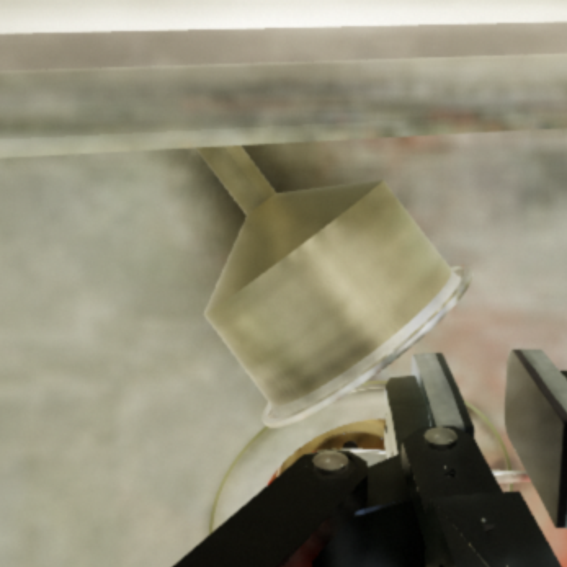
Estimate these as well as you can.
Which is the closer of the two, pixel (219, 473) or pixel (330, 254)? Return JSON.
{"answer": "pixel (330, 254)"}
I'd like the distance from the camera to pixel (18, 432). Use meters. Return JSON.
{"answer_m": 0.237}
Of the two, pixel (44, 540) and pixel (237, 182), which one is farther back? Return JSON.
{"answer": "pixel (44, 540)"}
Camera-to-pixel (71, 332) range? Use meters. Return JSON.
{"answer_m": 0.227}
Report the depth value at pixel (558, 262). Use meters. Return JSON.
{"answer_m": 0.249}
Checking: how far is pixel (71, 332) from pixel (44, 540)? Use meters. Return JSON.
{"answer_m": 0.079}
